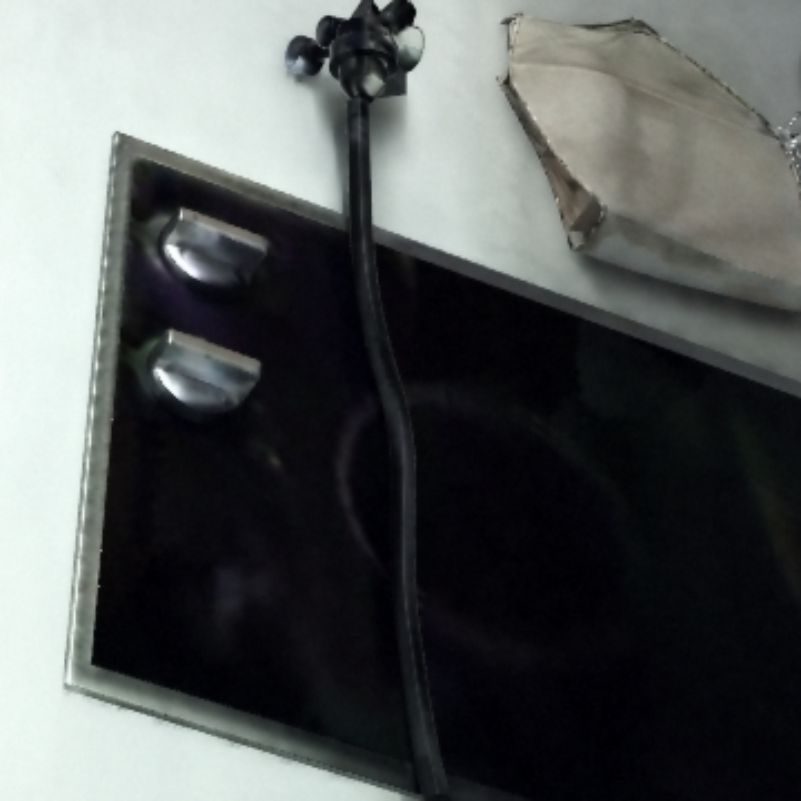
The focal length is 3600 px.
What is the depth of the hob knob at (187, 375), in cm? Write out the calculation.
Actual size ≈ 4.3 cm
Opposite edges: (147, 360), (244, 398)
Size in the image = √((244 - 147)² + (398 - 360)²) = 104 px
Depth = focal length · actual size / size in the image = 3600 · 4.3 / 104 = 148.8 cm
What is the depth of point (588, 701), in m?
1.462
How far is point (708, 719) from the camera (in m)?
1.486
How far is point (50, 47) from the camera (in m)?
1.581
